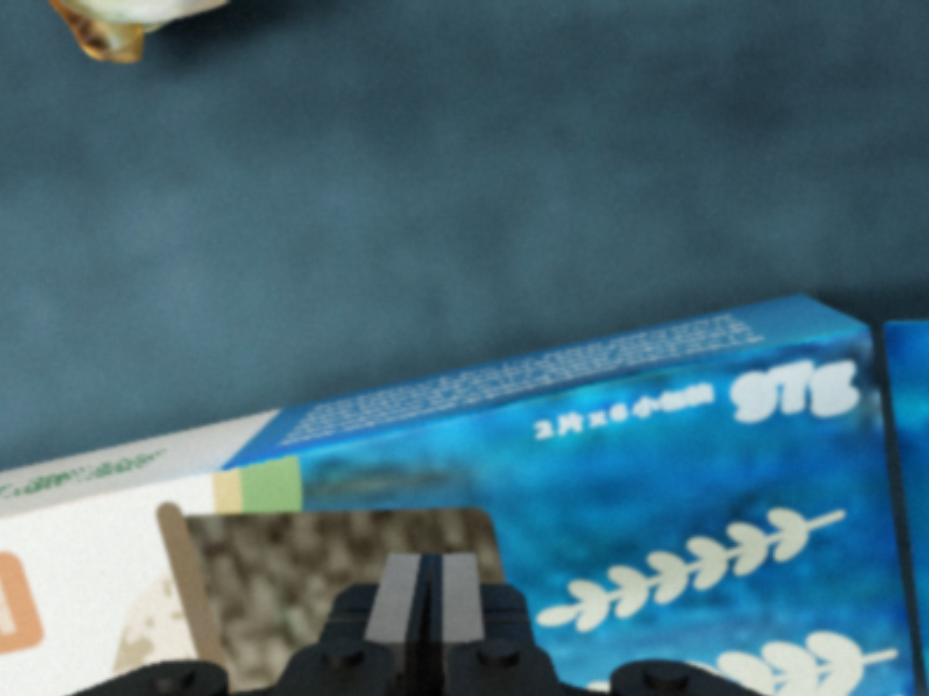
1. Looking down from my wrist, is the surface at (599, 199) off to my left?
no
2. How far do you have to raise or lower the gripper, in its own frame, to point straight at the surface at (599, 199)?
66 mm up
3. Which way and how far, horizontally and vertically, to line the fingers up with the surface at (792, 436)?
64 mm right / 23 mm up
4. How far does the hand have to reach forward to get level with the surface at (599, 199)?
83 mm
5. Along the approach axis only, how far from the fingertips to the surface at (792, 436)?
33 mm
